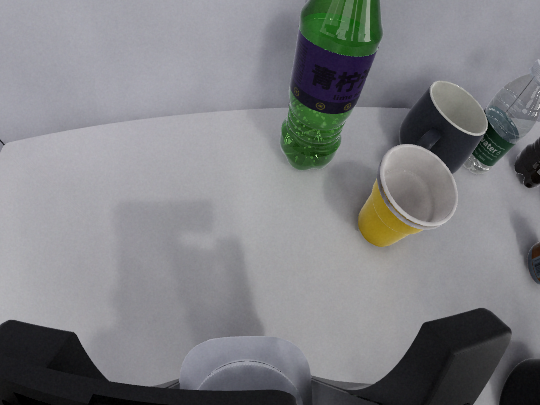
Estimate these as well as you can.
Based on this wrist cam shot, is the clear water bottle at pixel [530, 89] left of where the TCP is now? No.
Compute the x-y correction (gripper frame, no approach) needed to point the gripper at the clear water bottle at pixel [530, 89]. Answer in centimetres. Move the gripper 30.3 centimetres to the right and 19.0 centimetres up.
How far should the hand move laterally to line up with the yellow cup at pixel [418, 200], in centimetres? Close to 16.9 centimetres to the right.
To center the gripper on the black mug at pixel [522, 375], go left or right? That's right.
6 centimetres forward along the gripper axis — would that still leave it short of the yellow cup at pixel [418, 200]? Yes.
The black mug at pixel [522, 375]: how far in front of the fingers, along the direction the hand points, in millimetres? It's 7 millimetres.
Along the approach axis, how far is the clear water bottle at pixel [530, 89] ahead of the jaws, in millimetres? 101 millimetres or so.
